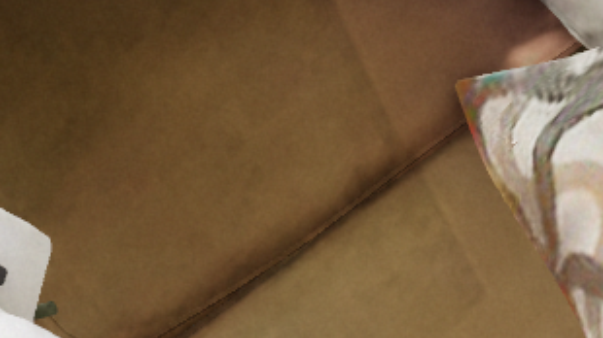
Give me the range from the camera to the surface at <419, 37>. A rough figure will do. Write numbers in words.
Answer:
eleven feet
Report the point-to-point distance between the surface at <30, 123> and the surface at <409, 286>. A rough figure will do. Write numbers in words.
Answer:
one foot
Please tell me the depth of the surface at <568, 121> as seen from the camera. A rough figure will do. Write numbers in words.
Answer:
ten feet
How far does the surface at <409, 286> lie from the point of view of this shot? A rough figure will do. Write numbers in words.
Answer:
eleven feet
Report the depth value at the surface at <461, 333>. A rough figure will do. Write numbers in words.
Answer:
eleven feet
